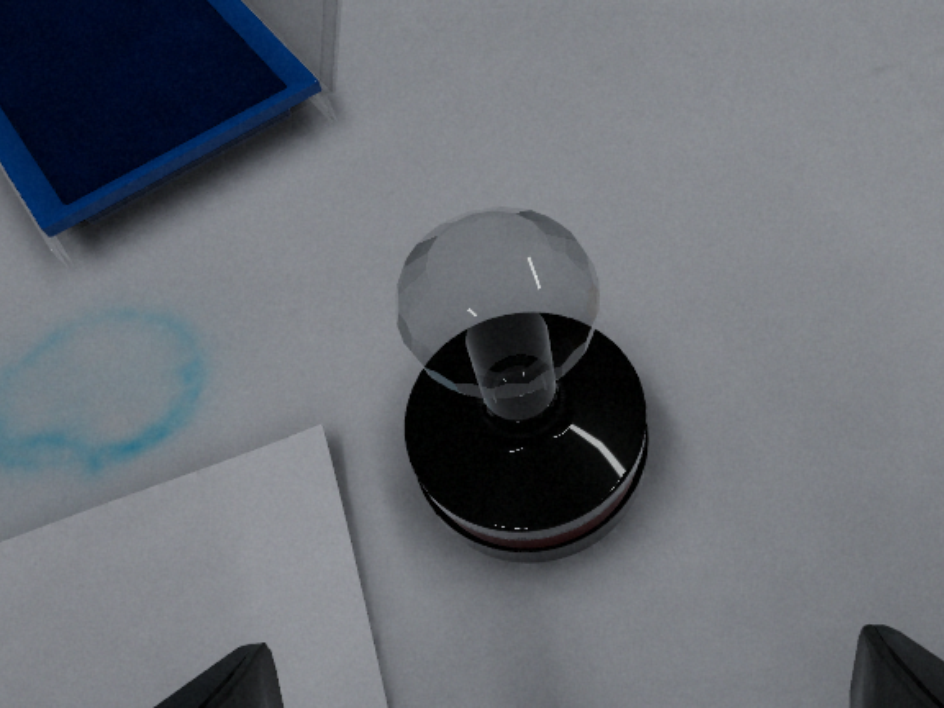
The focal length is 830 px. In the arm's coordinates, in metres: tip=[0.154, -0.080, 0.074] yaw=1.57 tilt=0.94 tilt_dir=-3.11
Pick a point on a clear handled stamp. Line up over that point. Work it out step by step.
Clear handled stamp: pixel (494, 431)
Spot straight below the gripper: below the picture
Error right in the picture ≈ -0.016 m
Error up in the picture ≈ 0.057 m
Picture right, in the arm's axes = (cos(yaw), sin(yaw)) = (cos(1.57), sin(1.57)) = (0.001, 1.000)
Picture up, in the arm's axes = (-sin(yaw), cos(yaw)) = (-1.000, 0.001)
Move = error right · picture right + error up · picture up = -0.016 · (0.001, 1.000) + 0.057 · (-1.000, 0.001) = (-0.057, -0.016) m
Target = tip + move = (0.154, -0.080) + (-0.057, -0.016) = (0.097, -0.096) m
Length of the move = √((-0.057)² + (-0.016)²) = 0.059 m
Lined up to begin with (within 0.02 m)? 0.059 ≥ 0.02, so no
